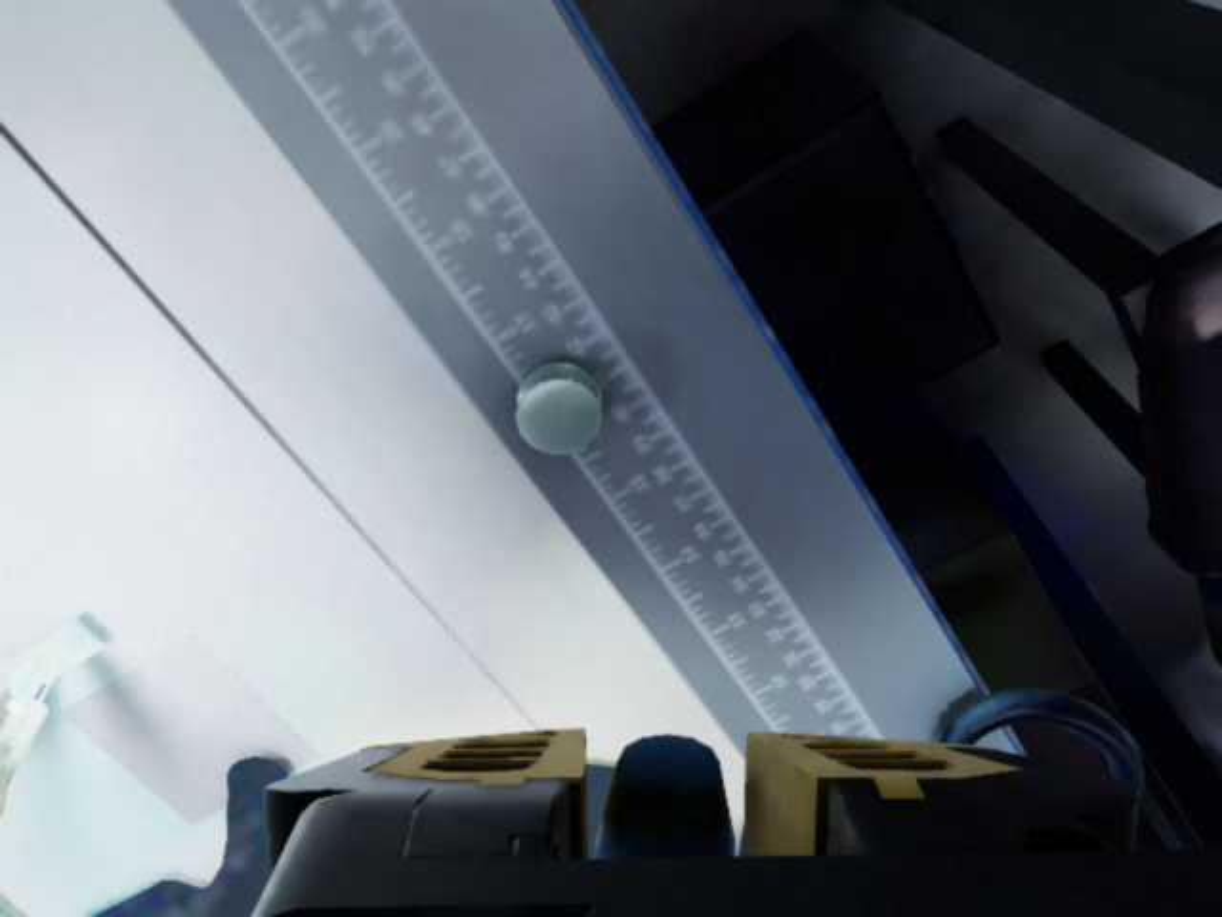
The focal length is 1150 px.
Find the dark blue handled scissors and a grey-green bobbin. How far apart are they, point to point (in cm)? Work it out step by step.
Dark blue handled scissors: at (1016, 705), depth ≈ 31.1 cm
Grey-green bobbin: at (556, 394), depth ≈ 25.8 cm
Gap across the image ≈ 14.7 cm
Depth gap = 31.1 - 25.8 = 5.3 cm
Straight-line distance = √(gap across the image² + depth gap²) = √(14.7² + 5.3²) = 15.6 cm
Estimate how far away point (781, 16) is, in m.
0.905
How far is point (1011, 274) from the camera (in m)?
1.022
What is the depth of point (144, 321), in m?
0.256
